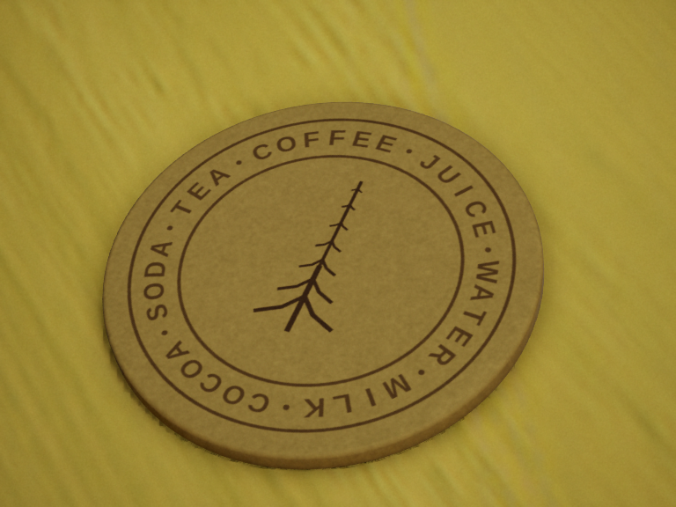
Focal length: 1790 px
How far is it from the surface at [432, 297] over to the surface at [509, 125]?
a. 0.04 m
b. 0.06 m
b

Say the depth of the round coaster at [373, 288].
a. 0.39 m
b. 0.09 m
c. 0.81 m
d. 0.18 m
a

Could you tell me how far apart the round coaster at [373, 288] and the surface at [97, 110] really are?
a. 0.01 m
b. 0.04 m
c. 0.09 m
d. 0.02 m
c

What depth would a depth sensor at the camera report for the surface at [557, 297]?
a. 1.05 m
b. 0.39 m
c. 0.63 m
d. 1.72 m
b

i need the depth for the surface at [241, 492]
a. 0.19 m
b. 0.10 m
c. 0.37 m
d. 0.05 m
c

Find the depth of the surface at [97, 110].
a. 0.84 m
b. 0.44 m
b

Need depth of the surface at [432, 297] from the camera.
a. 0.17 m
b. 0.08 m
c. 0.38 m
c

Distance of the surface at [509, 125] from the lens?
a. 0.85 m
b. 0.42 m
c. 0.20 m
b

